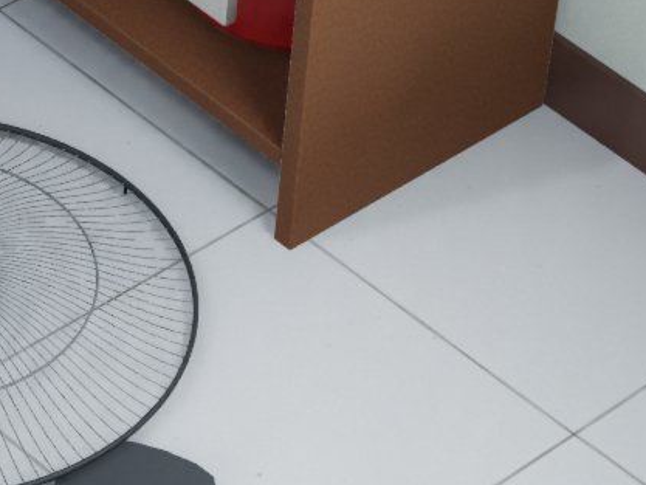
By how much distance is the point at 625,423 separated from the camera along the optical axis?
339.3cm

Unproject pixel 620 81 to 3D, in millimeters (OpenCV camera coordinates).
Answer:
(299, -162, 3634)

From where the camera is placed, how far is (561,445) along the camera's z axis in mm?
3365

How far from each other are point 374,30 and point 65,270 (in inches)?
14.96

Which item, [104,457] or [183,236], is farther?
[183,236]

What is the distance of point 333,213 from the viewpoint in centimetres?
355.7

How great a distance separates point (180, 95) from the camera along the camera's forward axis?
370.4 centimetres

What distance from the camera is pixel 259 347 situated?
3.431 meters

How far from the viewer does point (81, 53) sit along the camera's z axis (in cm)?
374.3

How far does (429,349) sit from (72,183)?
0.411m

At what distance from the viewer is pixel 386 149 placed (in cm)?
356.3

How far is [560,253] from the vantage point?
140.43 inches

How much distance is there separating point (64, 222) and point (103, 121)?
0.528 ft

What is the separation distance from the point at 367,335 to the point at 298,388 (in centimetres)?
10.3

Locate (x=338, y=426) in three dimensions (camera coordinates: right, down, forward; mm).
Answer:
(14, 171, 3359)

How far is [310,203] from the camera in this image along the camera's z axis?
351.7 centimetres

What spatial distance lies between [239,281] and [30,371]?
0.907ft

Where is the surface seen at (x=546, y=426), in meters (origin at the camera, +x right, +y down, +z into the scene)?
(0.208, 0.172, 3.382)

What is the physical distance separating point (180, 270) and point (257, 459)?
26.5cm

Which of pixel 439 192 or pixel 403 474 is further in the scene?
pixel 439 192
